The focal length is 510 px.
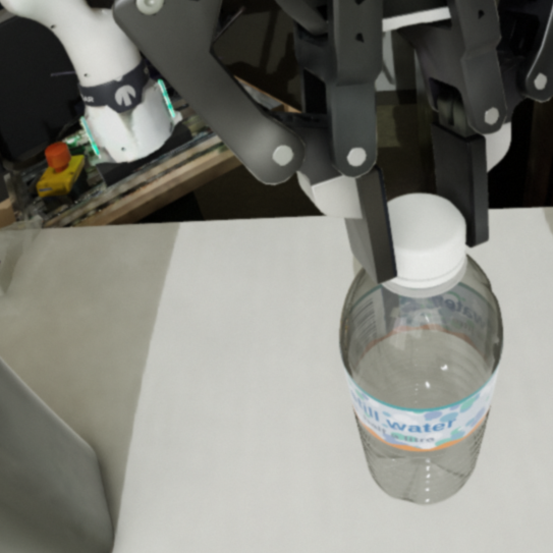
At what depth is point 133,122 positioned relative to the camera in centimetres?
78.4

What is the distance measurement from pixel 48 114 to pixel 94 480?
3.143 feet

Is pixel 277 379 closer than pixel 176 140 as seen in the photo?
Yes

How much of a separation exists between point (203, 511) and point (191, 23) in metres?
0.310

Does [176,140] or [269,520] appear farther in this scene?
[176,140]

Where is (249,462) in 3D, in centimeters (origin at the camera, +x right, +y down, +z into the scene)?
(-2.2, 12.9, 34.1)

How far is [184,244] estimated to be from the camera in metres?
0.515

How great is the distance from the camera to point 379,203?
135 millimetres

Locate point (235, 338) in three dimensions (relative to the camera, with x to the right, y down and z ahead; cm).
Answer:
(-3.4, 5.1, 41.9)

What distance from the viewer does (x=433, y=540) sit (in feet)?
0.904

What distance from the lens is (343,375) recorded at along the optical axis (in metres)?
0.373

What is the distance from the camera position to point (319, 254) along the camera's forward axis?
0.465 m

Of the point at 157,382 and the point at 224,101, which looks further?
the point at 157,382

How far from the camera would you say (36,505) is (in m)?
0.248

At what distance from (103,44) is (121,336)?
477 mm

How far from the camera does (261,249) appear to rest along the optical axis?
487 millimetres

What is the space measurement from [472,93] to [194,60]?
0.237ft

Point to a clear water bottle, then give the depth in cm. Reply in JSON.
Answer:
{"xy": [432, 387], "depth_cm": 16.8}
